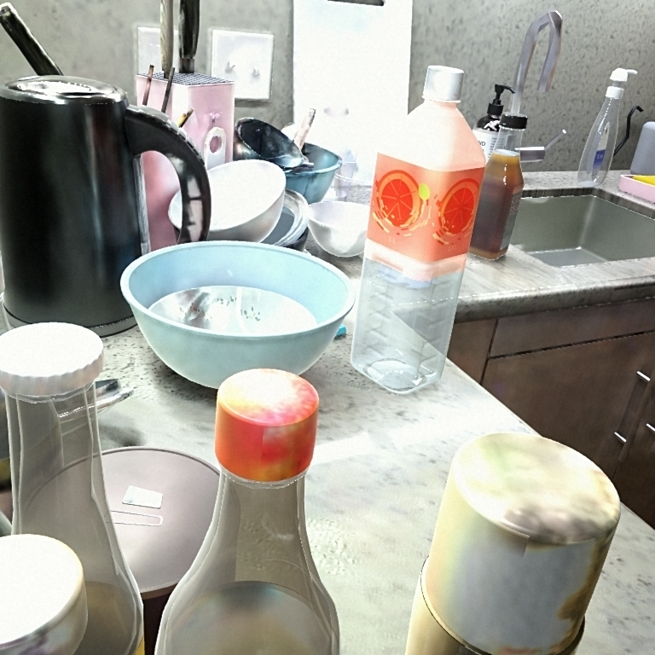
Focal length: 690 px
Along the viewing direction, how far away is the point at (583, 2)?
[A] 457.6 cm
[B] 220.5 cm
[C] 153.1 cm
[D] 317.6 cm
-> [C] 153.1 cm
The point at (373, 212) from the black handle seen at (40, 55), distance?
[A] 78.8 cm
[B] 44.9 cm
[C] 138.1 cm
-> [B] 44.9 cm
The clear plastic bottle seen at (398, 275) is how far from the camera?
[A] 63.9 cm
[B] 38.9 cm
-> [A] 63.9 cm
